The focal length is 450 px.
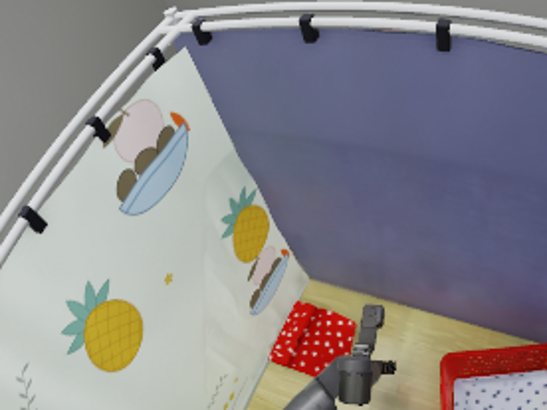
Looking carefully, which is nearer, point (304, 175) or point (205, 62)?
point (205, 62)

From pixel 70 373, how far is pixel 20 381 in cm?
9.9

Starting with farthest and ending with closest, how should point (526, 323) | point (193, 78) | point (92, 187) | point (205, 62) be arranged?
point (526, 323), point (205, 62), point (193, 78), point (92, 187)

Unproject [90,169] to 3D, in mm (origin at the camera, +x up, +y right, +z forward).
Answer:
(55, -254, 596)

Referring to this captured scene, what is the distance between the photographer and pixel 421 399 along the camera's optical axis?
100.3 centimetres

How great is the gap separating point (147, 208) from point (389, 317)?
74.8 centimetres

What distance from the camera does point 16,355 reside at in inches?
20.91

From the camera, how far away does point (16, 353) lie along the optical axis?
53.1cm

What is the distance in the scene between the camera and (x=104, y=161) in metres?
0.618

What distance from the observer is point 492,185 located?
683 millimetres

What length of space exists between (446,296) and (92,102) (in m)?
0.889

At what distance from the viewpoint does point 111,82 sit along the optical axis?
2.154 ft

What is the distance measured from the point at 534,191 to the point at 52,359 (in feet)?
2.589

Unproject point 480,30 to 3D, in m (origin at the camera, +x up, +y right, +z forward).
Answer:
(0.221, 0.248, 0.488)

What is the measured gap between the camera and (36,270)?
555mm

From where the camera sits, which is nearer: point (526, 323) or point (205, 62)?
point (205, 62)

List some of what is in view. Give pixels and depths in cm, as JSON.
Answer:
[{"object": "white polka dot skirt", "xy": [500, 403], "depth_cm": 91.2}, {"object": "red polka dot skirt", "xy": [298, 347], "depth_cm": 116.7}]

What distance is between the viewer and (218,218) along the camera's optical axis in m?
0.890
